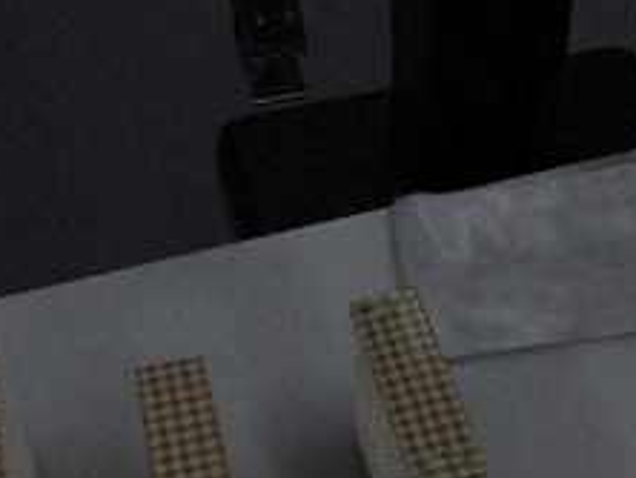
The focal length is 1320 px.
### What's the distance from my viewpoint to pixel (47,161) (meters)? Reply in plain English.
1.99 metres, roughly.

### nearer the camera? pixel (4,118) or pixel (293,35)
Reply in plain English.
pixel (293,35)

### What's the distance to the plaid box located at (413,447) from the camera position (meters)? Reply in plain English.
The plaid box located at (413,447) sits about 0.52 metres away.

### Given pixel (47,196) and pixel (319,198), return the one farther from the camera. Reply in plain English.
It's pixel (47,196).

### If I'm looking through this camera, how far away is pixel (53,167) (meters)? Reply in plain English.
Estimated at 1.98 metres.

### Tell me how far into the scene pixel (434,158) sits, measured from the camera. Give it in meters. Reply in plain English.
About 1.44 metres.

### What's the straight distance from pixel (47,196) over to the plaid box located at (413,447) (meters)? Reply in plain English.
I get 1.49 metres.

